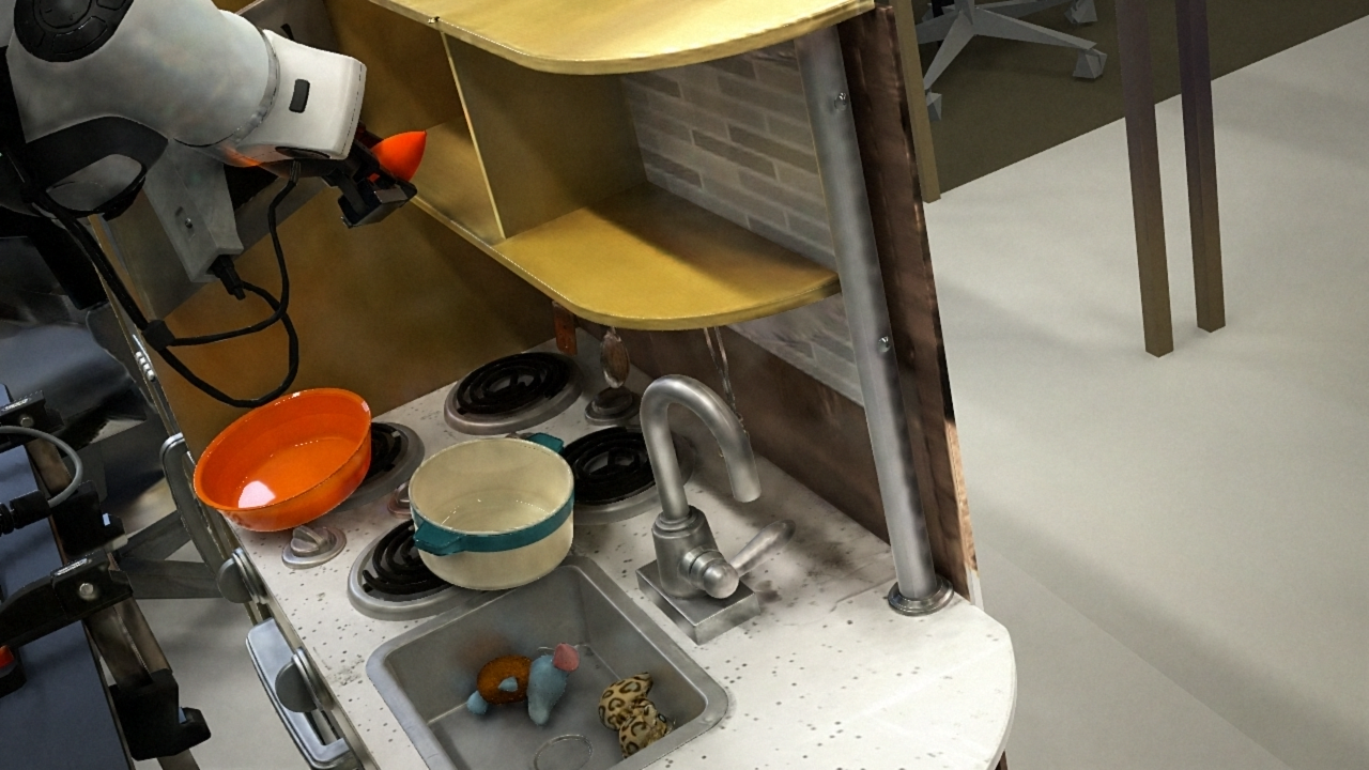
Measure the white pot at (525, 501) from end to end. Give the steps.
True size ~ 11.8 cm
Edges: (414, 522), (573, 505)
Size in the image = sqrt((573 - 414)**2 + (522 - 505)**2) = 160 px
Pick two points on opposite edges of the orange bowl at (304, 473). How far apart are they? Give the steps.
True size ~ 15.2 cm
Edges: (202, 501), (370, 424)
Size in the image = sqrt((370 - 202)**2 + (501 - 424)**2) = 185 px
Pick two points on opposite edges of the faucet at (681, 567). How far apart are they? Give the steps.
True size ~ 9.0 cm
Edges: (653, 522), (723, 633)
Size in the image = sqrt((723 - 653)**2 + (633 - 522)**2) = 131 px
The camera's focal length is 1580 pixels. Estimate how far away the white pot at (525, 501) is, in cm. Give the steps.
Depth = focal length * true size / size in the image = 1580 * 11.8 / 160 = 116.5 cm
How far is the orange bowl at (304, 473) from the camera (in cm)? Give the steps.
Depth = focal length * true size / size in the image = 1580 * 15.2 / 185 = 129.8 cm
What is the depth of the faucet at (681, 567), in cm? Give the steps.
Depth = focal length * true size / size in the image = 1580 * 9.0 / 131 = 108.5 cm
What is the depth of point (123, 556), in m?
2.25
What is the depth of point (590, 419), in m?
1.39
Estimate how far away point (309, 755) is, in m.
1.28
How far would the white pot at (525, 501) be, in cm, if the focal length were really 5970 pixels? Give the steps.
Depth = focal length * true size / size in the image = 5970 * 11.8 / 160 = 440.3 cm
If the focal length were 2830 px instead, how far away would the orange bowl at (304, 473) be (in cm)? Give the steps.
Depth = focal length * true size / size in the image = 2830 * 15.2 / 185 = 232.5 cm
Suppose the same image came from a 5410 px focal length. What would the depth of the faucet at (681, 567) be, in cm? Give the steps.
Depth = focal length * true size / size in the image = 5410 * 9.0 / 131 = 371.7 cm
